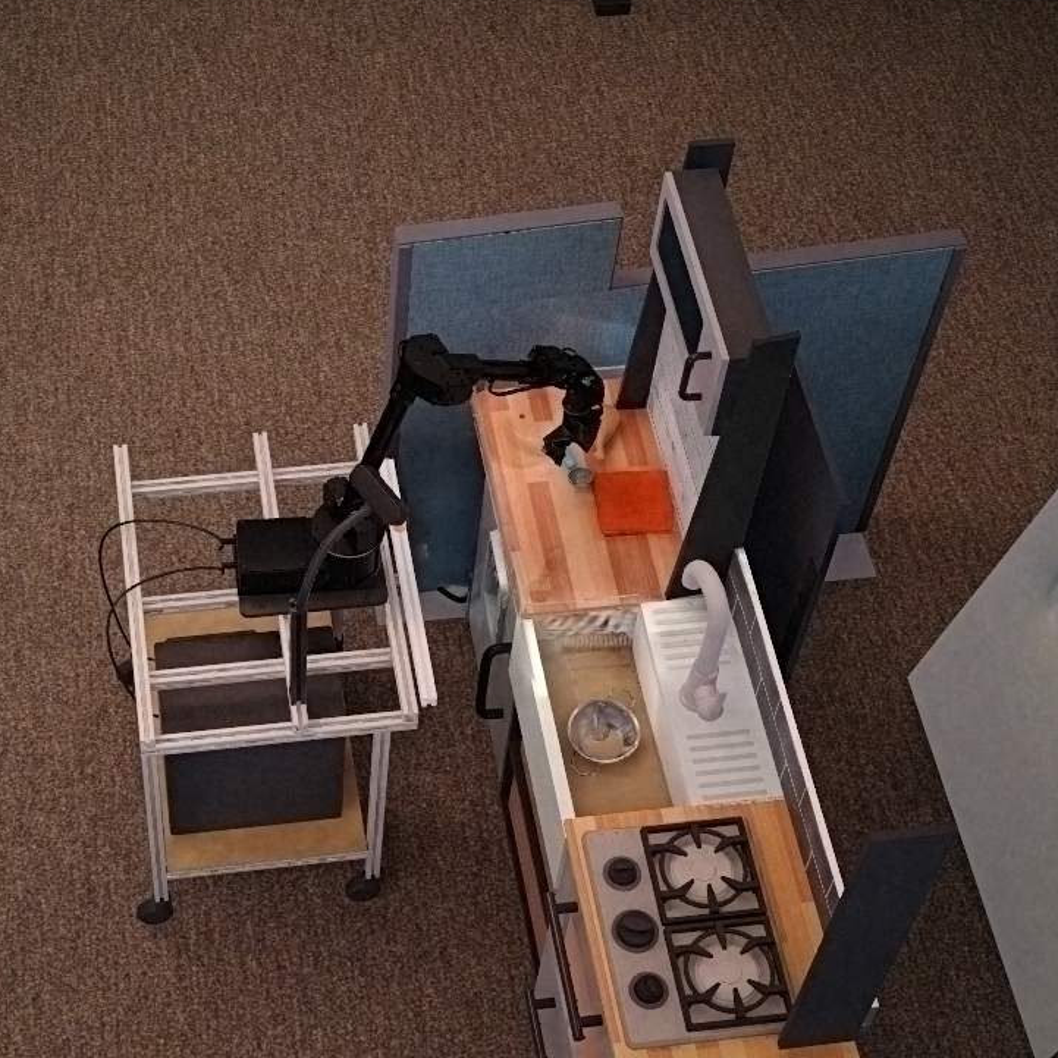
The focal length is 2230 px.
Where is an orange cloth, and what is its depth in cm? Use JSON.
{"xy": [618, 493], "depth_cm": 315.1}
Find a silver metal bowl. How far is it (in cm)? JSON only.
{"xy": [605, 712], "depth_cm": 304.7}
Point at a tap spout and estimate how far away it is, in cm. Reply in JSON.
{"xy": [713, 634], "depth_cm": 281.8}
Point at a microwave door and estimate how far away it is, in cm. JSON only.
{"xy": [669, 226], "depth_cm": 287.5}
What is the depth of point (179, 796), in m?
3.12
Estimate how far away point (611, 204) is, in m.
3.07
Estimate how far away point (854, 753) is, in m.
3.53
